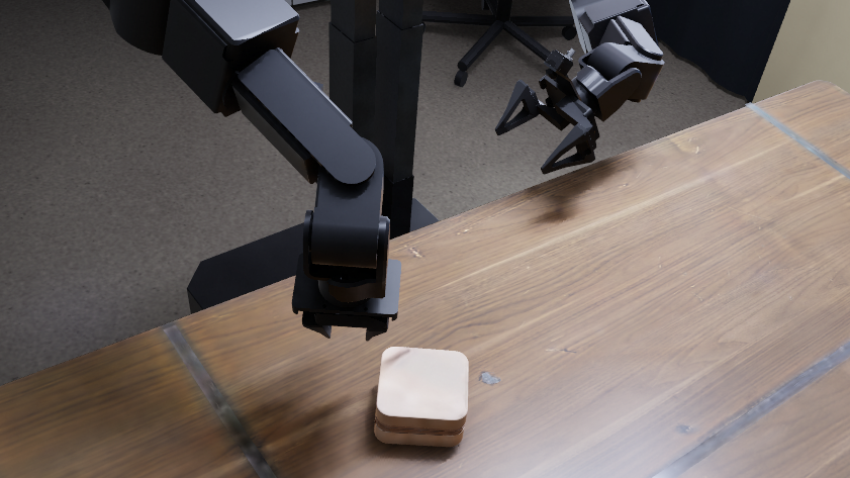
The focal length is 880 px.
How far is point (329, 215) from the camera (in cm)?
77.8
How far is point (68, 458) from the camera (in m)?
0.89
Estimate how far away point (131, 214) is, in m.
2.41
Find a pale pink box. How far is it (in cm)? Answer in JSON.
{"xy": [431, 404], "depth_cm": 93.5}
